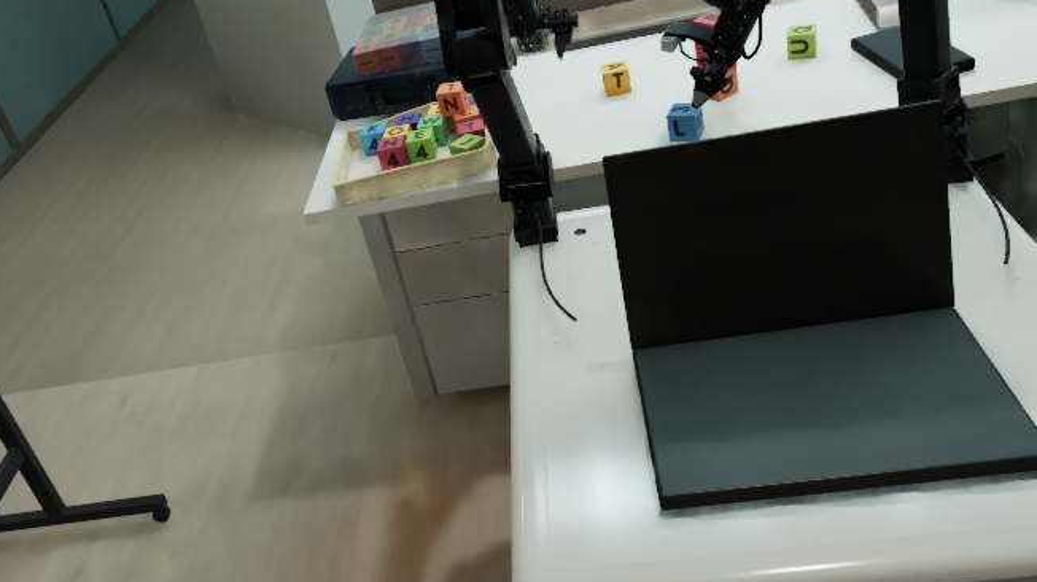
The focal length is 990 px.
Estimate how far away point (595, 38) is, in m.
2.288
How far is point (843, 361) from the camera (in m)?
1.131
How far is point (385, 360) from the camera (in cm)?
266.9
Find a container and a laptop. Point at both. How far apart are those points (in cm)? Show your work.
Container: pixel (365, 183), depth ~ 181.7 cm
Laptop: pixel (746, 247), depth ~ 117.9 cm
Gap in the image plane ~ 50.7 cm
Depth gap = 181.7 - 117.9 = 63.8 cm
Distance = sqrt(gap in the image plane**2 + depth gap**2) = sqrt(50.7**2 + 63.8**2) = 81.5 cm
